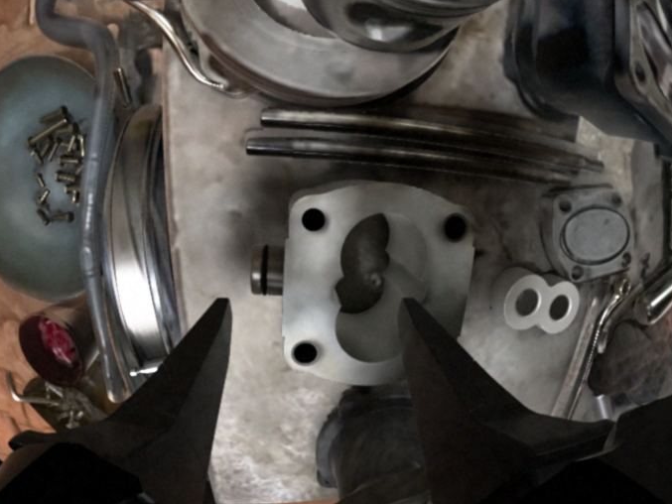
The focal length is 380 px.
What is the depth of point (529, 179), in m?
0.221
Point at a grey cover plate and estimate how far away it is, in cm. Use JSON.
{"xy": [594, 223], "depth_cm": 22.1}
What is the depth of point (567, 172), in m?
0.231
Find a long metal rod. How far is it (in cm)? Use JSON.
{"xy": [519, 170], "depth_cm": 21.9}
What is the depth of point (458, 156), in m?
0.219
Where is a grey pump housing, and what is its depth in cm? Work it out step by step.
Position in the image: (414, 246)
Opposite edges: (251, 266), (467, 297)
Apparent span = √((467 − 251)² + (297 − 266)²) = 218 px
Real span ≈ 11.2 cm
Distance = focal length × real span / apparent span = 380 × 11.2 / 218 = 19.5 cm
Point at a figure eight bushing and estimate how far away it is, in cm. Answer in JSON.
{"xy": [542, 306], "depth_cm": 22.9}
